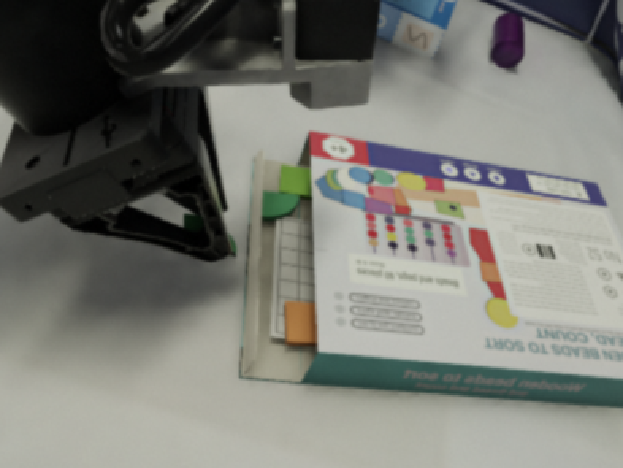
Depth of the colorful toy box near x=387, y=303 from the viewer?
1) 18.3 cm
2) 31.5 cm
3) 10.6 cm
2)

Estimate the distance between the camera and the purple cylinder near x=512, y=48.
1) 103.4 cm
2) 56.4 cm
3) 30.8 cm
2)

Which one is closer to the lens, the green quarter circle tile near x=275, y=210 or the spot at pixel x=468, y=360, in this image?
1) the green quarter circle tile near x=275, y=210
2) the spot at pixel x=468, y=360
2)

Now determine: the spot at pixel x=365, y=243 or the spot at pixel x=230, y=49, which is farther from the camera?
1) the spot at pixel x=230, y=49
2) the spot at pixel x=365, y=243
2)

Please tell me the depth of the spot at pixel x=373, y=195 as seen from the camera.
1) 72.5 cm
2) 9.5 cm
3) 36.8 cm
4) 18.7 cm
3)

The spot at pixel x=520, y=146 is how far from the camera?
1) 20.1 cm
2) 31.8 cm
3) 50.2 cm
3)

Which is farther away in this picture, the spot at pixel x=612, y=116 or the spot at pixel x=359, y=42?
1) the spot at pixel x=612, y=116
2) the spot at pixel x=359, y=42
1)

